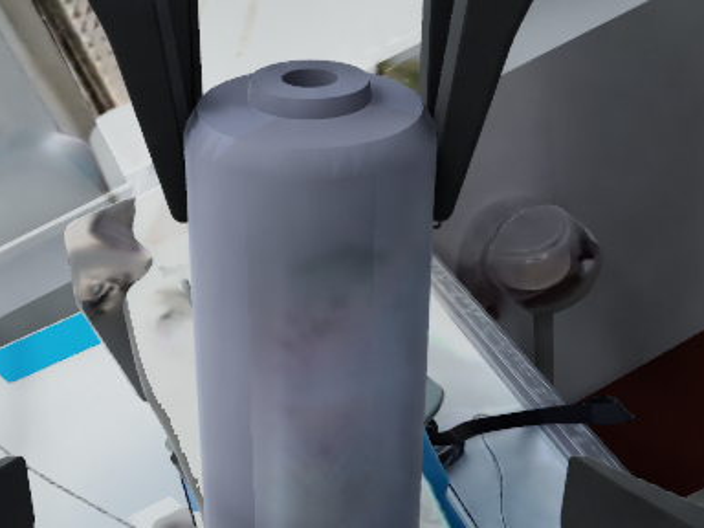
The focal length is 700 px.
> Estimate the camera's range to pixel x=274, y=92. Roughly is fine.
0.10 meters
> Which is nearer to the camera, would you say: the lilac thread spool located at x=279, y=208 or the black cord located at x=585, y=413?
the lilac thread spool
> At what distance from the camera does pixel x=424, y=178 appear? Roughly is fine.
0.11 meters
